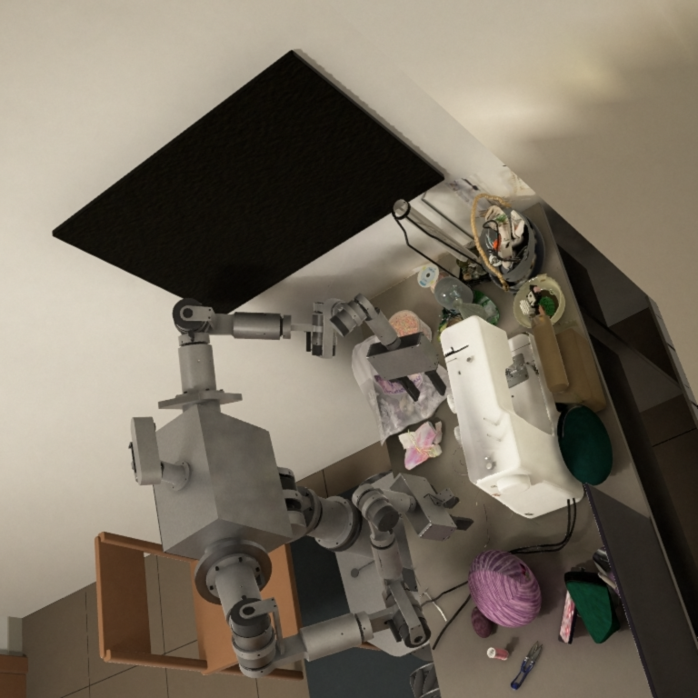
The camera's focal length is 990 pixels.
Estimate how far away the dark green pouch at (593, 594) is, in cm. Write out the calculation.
Real size ~ 12.8 cm
Edge pixels: (582, 571), (613, 633)
Apparent size = sqrt((613 - 582)**2 + (633 - 571)**2) = 69 px
Distance = focal length * real size / apparent size = 990 * 12.8 / 69 = 183.7 cm
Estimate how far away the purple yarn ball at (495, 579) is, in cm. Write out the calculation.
Real size ~ 17.8 cm
Edge pixels: (474, 558), (534, 618)
Apparent size = sqrt((534 - 474)**2 + (618 - 558)**2) = 85 px
Distance = focal length * real size / apparent size = 990 * 17.8 / 85 = 207.3 cm
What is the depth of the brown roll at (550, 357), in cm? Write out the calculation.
Real size ~ 18.2 cm
Edge pixels: (539, 314), (559, 391)
Apparent size = sqrt((559 - 539)**2 + (391 - 314)**2) = 80 px
Distance = focal length * real size / apparent size = 990 * 18.2 / 80 = 225.2 cm
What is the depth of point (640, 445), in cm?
235.2
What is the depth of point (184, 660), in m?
2.951
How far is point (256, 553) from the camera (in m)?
2.095
